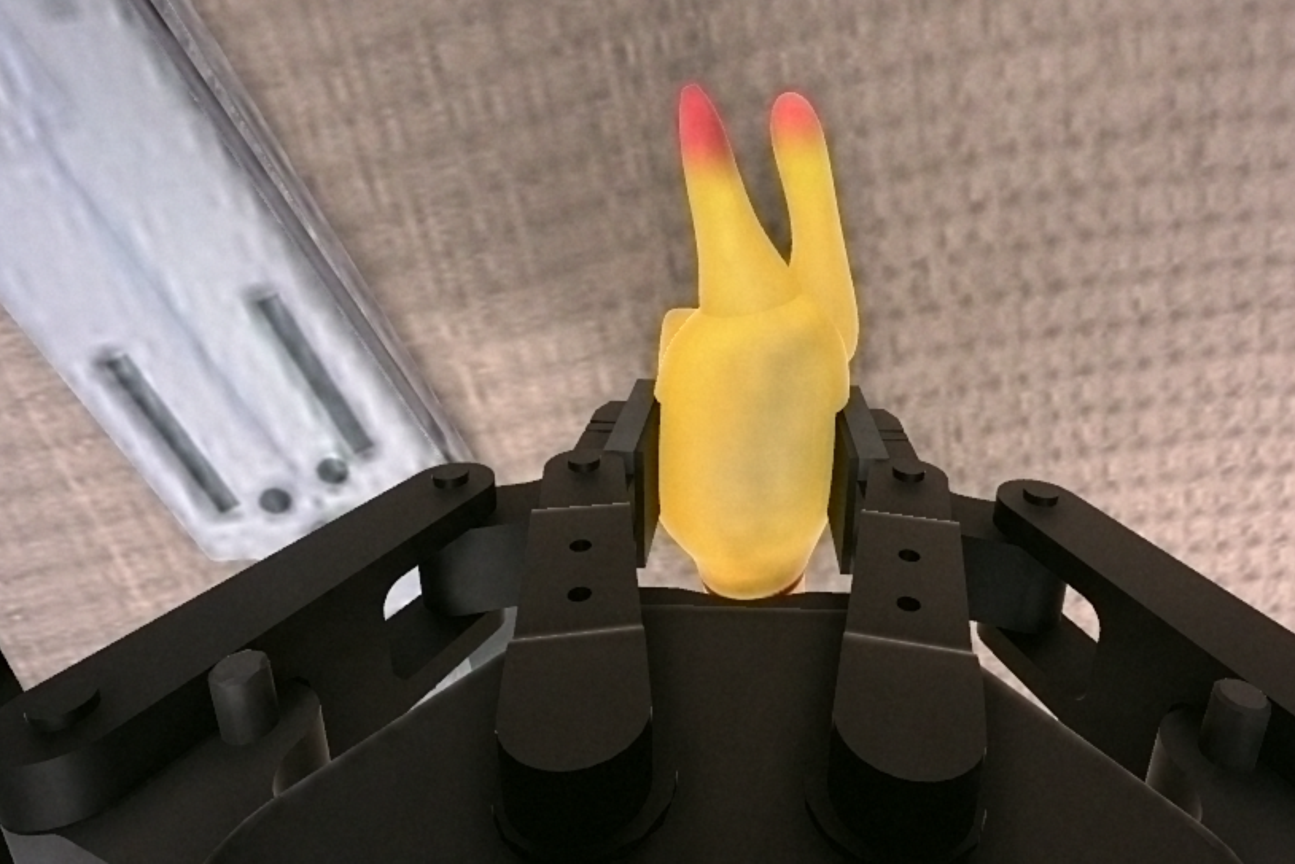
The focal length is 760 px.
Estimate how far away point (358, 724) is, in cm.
9.2
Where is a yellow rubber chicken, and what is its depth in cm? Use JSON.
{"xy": [748, 365], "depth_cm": 13.4}
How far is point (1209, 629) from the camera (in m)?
0.08
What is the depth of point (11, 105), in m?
0.15
